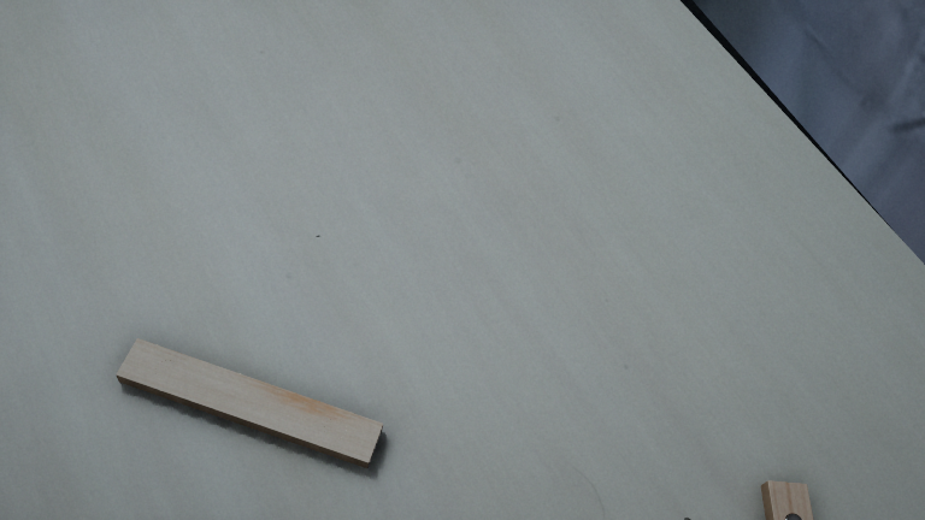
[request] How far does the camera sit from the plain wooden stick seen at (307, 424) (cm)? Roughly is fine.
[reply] approximately 34 cm
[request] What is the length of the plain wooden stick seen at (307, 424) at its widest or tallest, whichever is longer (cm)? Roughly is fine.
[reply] approximately 11 cm
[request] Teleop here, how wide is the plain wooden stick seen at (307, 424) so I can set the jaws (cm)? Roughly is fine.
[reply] approximately 2 cm
